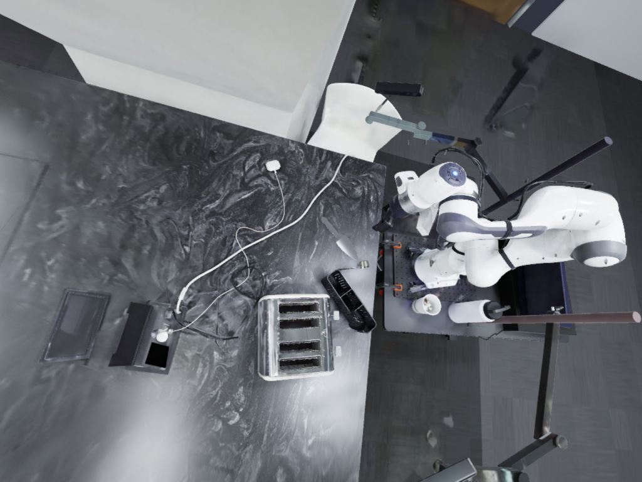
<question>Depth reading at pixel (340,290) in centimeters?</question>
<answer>The camera is 122.7 cm from pixel (340,290).</answer>
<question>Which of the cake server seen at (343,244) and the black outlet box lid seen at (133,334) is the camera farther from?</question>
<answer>the cake server</answer>
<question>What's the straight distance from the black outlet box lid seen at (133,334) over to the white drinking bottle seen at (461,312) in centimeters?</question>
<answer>They're about 129.9 cm apart.</answer>
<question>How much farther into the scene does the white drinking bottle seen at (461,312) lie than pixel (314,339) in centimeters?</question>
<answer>by 35.4 cm</answer>
